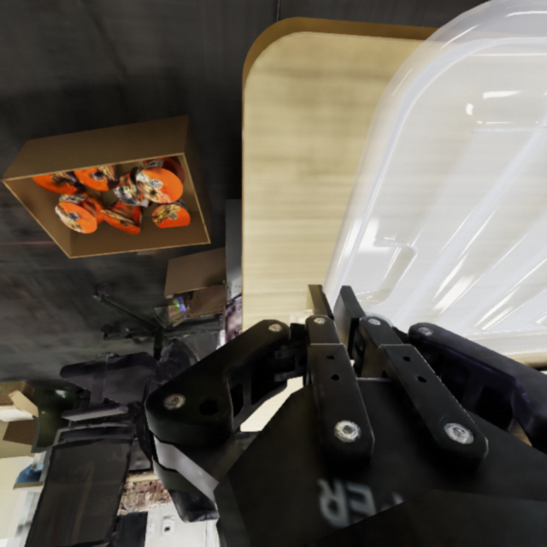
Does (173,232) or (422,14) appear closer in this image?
(422,14)

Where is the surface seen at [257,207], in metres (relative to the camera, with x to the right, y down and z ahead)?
(-0.009, -0.036, 0.171)

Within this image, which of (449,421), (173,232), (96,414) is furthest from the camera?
(96,414)

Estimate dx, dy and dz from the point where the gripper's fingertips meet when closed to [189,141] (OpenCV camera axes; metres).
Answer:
(-0.287, -0.420, 0.787)

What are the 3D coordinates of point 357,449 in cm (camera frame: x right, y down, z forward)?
(1.8, 3.8, 6.7)

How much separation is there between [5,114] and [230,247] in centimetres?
77.0

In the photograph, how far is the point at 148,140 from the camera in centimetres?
92.2

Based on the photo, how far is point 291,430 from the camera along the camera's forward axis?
79mm

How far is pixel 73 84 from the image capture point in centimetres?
88.9

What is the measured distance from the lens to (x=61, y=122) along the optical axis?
38.09 inches

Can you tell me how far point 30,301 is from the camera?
1661mm

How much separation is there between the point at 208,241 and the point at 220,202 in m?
0.214

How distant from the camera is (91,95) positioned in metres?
0.917

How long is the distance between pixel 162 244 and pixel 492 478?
1196mm

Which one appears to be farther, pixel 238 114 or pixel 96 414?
pixel 96 414

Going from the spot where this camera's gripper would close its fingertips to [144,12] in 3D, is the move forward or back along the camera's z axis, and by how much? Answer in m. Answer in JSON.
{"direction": "forward", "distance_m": 0.611}

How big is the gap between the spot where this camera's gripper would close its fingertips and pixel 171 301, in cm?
126.0

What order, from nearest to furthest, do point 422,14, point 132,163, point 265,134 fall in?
point 265,134, point 422,14, point 132,163

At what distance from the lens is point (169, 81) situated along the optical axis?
2.993ft

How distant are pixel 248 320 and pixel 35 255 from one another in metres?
1.546

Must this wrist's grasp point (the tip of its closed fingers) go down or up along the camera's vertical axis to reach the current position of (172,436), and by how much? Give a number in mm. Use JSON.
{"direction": "down", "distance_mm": 26}

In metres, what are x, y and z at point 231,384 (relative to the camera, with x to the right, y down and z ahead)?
(-0.013, 0.035, 0.098)

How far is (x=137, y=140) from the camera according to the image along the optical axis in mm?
929

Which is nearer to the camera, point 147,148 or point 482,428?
point 482,428

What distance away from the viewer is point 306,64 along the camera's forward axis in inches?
4.63

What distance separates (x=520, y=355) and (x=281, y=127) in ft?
1.543

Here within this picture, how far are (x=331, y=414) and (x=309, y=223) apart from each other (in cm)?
12.6
